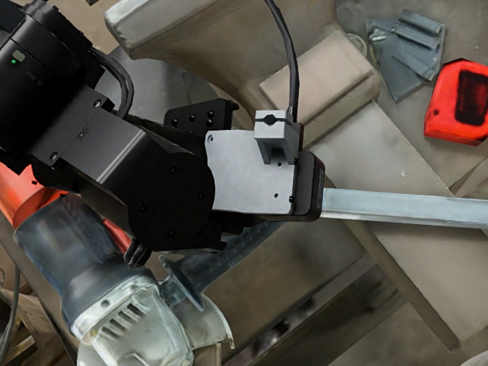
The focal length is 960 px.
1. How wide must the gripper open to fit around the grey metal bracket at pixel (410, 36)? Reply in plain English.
The grey metal bracket at pixel (410, 36) is roughly 7.2 cm across.
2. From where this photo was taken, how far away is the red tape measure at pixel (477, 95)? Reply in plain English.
In this image, the depth of the red tape measure at pixel (477, 95) is roughly 82.3 cm.
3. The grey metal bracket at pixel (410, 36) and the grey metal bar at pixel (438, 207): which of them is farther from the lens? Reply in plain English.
In this photo, of the grey metal bracket at pixel (410, 36) and the grey metal bar at pixel (438, 207), the more distant one is the grey metal bracket.
